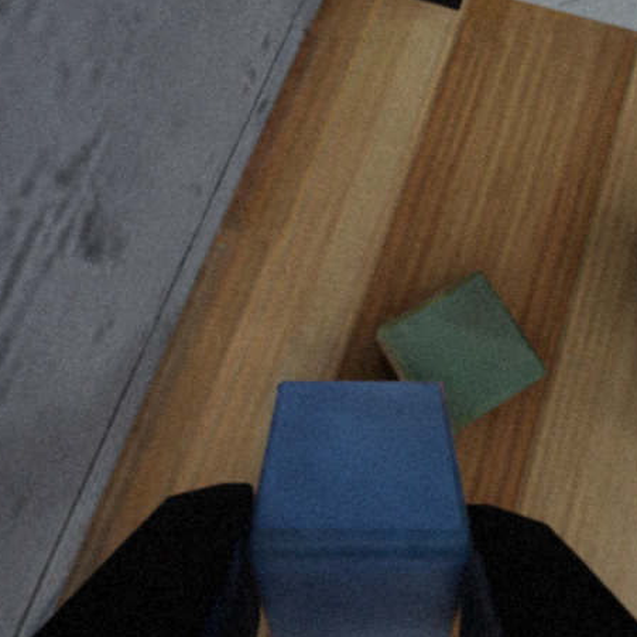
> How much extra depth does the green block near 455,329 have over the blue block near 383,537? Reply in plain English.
It's 4.6 cm farther away.
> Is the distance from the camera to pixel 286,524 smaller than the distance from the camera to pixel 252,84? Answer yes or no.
Yes.
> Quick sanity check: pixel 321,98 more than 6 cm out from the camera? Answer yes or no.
Yes.
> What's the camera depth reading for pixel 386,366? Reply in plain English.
Pixel 386,366 sits about 14.1 cm away.
